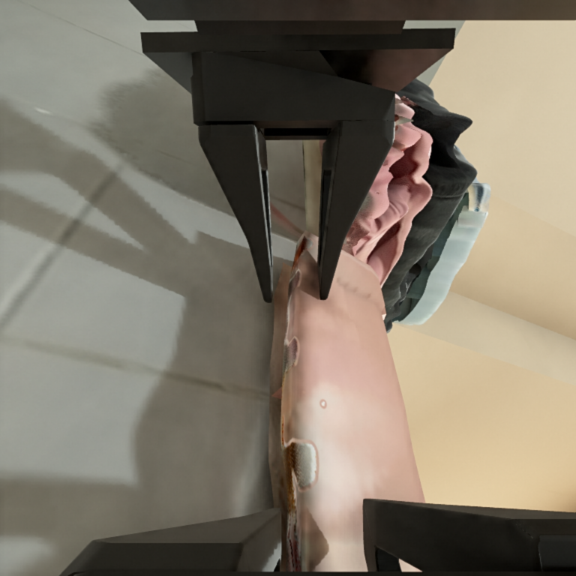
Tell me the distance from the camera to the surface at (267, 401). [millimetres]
156
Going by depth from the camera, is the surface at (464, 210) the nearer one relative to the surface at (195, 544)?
no
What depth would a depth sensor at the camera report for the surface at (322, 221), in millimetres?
181
